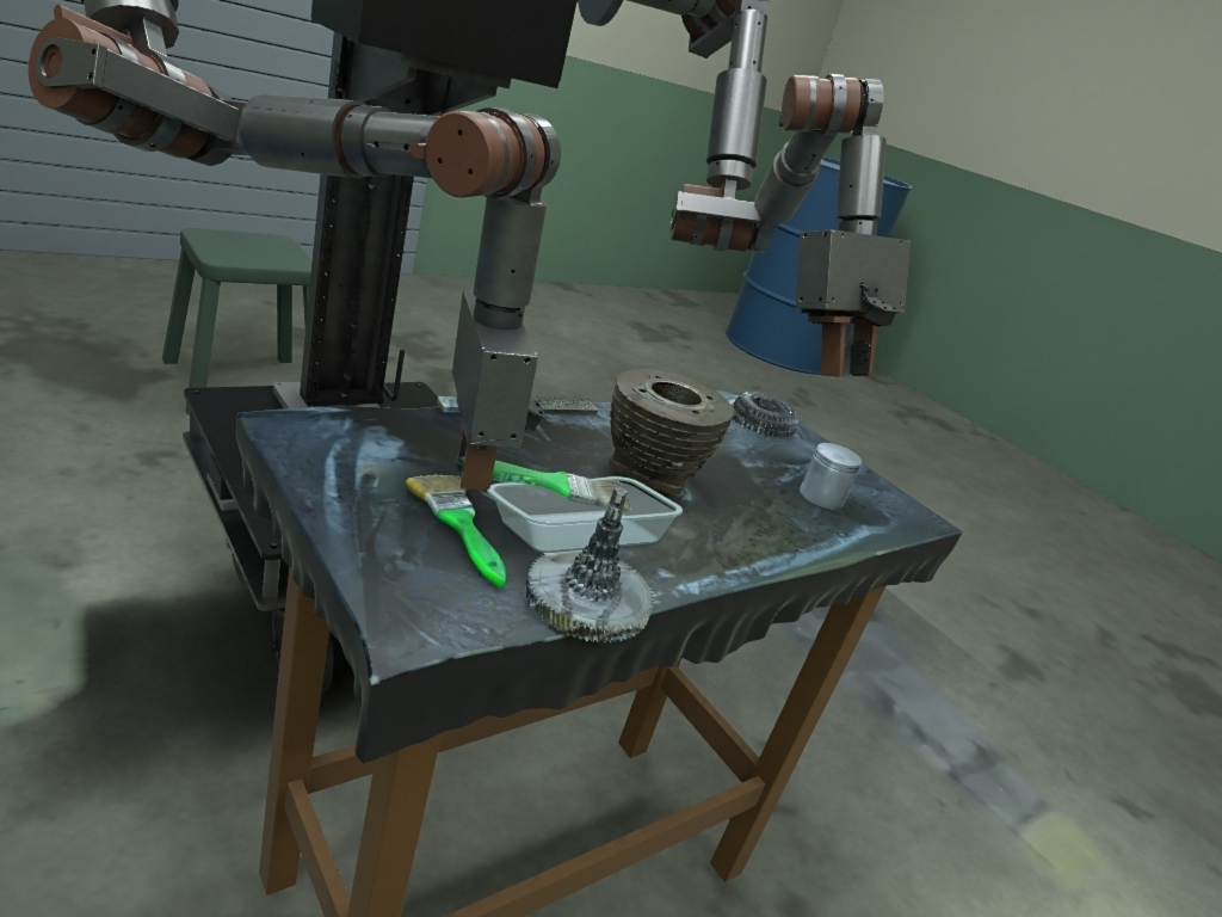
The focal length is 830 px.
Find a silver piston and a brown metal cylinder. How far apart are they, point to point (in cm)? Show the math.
Silver piston: at (832, 485), depth ≈ 99.1 cm
Brown metal cylinder: at (652, 430), depth ≈ 84.6 cm
Difference across the image ≈ 23.1 cm
Depth difference = 99.1 − 84.6 = 14.5 cm
Distance = √(difference across the image² + depth difference²) = √(23.1² + 14.5²) = 27.3 cm
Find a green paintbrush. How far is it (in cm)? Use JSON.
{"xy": [508, 473], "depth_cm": 77.4}
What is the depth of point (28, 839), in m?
1.11
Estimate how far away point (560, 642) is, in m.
0.68
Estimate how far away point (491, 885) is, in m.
1.23
